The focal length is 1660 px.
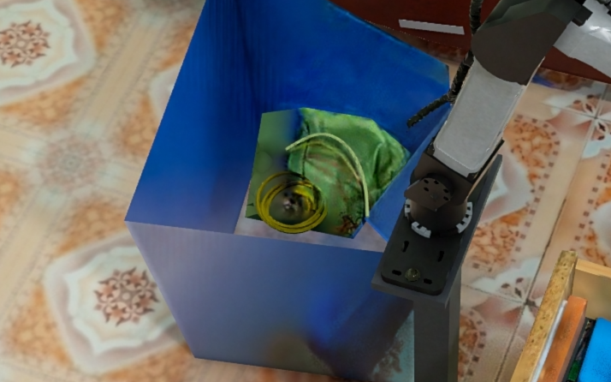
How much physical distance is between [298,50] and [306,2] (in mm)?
114

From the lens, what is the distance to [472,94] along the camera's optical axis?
1.589m

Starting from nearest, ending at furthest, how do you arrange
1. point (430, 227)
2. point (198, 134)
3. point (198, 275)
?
point (430, 227) → point (198, 275) → point (198, 134)

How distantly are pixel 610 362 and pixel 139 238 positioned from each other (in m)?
0.710

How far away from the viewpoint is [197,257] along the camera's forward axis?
2273 millimetres

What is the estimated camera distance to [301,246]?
2191mm

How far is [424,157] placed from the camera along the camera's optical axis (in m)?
1.696

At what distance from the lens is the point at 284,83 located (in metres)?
2.640

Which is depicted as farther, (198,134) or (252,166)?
(252,166)

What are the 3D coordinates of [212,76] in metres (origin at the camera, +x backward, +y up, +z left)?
(-2.508, 0.173, 0.140)

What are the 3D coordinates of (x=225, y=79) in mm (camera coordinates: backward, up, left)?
(-2570, 173, 124)

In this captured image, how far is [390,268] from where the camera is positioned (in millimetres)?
1783

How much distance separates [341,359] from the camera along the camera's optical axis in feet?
8.158

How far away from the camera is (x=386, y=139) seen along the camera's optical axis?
7.952ft

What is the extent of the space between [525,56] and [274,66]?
1194mm

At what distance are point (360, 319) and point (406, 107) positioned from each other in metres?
0.336

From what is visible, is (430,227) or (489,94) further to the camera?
(430,227)
